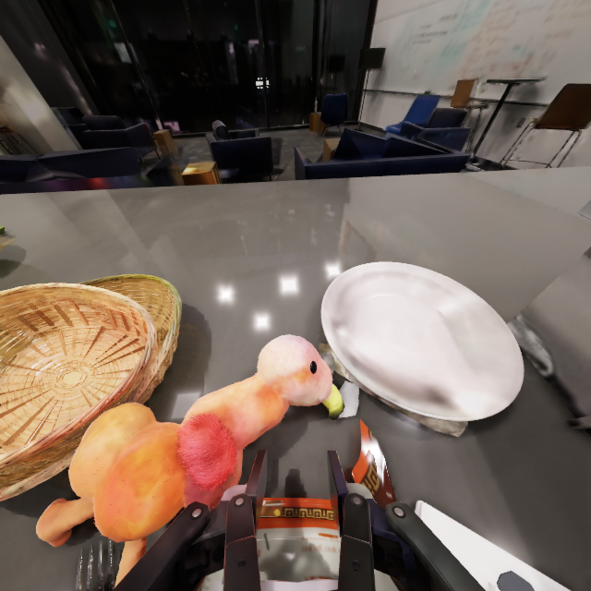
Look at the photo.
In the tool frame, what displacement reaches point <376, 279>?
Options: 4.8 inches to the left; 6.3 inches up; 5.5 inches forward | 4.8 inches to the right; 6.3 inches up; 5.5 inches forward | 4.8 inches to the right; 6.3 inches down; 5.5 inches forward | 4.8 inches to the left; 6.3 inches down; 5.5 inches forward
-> 4.8 inches to the right; 6.3 inches up; 5.5 inches forward
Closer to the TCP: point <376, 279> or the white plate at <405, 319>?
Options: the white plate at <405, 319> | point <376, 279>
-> the white plate at <405, 319>
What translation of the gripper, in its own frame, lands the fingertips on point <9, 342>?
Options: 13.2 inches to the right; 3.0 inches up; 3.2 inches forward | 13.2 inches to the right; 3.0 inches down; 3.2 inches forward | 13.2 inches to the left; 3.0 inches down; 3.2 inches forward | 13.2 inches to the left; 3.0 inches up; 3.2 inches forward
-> 13.2 inches to the left; 3.0 inches up; 3.2 inches forward
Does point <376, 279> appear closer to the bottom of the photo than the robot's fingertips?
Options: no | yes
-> no
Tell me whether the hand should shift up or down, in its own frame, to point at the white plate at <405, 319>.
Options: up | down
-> up
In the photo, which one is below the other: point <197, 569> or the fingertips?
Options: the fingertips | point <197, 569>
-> point <197, 569>
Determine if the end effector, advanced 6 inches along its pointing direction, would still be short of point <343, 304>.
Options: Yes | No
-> No
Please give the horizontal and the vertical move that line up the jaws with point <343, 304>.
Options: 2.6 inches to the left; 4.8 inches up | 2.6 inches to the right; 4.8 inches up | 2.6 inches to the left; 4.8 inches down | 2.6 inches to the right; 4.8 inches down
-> 2.6 inches to the right; 4.8 inches up
